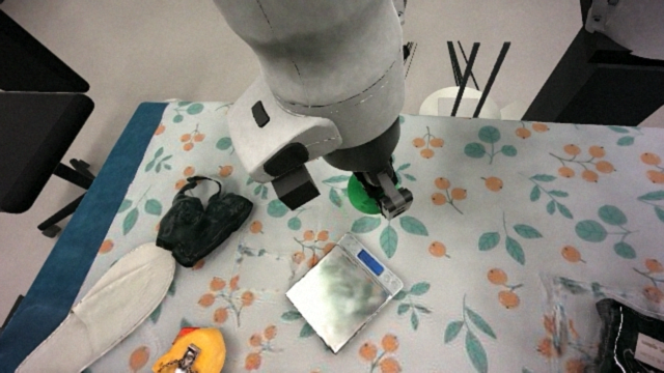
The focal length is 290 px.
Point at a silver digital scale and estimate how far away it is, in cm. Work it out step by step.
Location: (346, 276)
Endpoints: (310, 325), (377, 258)
Span in pixels = sqrt((377 - 310)^2 + (325 - 258)^2) = 95 px
True span: about 12.2 cm
Depth = focal length * true span / span in pixels = 290 * 12.2 / 95 = 37.2 cm
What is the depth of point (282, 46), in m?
0.128
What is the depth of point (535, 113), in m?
0.724
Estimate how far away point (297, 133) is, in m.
0.175
